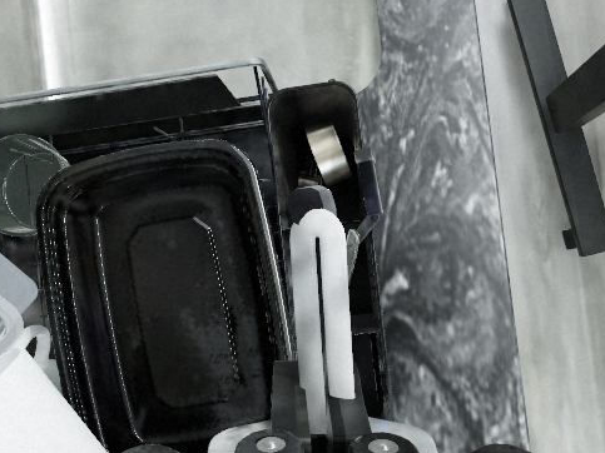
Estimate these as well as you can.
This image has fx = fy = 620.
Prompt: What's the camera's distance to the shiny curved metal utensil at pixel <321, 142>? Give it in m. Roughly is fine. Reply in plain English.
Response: Relative to the camera, the shiny curved metal utensil at pixel <321, 142> sits at a depth of 0.44 m.

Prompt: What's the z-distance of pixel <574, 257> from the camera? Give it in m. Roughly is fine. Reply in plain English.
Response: The range from the camera to pixel <574, 257> is 1.39 m.

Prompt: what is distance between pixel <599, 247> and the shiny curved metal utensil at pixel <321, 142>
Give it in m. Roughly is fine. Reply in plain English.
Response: The direct distance between pixel <599, 247> and the shiny curved metal utensil at pixel <321, 142> works out to 1.04 m.

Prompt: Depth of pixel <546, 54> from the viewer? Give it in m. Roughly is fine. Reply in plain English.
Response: Pixel <546, 54> appears at a camera distance of 1.32 m.

